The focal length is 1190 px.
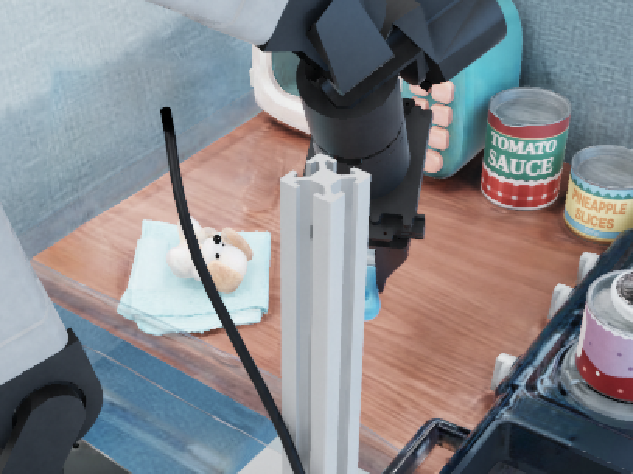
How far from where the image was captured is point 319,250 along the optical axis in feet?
1.174

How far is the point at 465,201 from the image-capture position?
3.302 ft

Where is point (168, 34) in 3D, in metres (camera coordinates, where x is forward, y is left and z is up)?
(1.149, 0.143, 0.195)

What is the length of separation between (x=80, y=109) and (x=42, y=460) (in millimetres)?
504

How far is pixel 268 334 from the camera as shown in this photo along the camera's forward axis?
0.862 m

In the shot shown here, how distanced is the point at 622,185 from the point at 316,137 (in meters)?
0.349

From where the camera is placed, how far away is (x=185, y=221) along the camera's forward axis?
1.346 feet

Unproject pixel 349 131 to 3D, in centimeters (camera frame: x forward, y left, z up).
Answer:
(66.1, -1.8, 5.9)

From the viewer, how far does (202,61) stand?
1.198m

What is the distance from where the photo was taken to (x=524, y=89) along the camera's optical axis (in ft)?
3.279

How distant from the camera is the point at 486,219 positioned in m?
0.984

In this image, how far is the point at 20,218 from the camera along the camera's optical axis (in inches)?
41.50

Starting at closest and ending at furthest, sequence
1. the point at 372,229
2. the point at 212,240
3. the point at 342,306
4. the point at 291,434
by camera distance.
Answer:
the point at 342,306 → the point at 291,434 → the point at 372,229 → the point at 212,240

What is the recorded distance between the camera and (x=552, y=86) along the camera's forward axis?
104.0 cm

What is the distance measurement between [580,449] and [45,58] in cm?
59.6

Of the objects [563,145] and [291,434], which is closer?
[291,434]

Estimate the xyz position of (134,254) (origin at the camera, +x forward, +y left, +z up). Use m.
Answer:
(0.940, 0.144, -0.014)

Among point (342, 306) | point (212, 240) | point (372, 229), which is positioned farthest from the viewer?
point (212, 240)

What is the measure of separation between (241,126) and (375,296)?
0.349m

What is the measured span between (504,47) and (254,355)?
348 millimetres

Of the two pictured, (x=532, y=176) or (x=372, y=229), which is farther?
(x=532, y=176)

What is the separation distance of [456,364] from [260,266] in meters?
0.174

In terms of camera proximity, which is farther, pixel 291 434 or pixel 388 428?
pixel 388 428
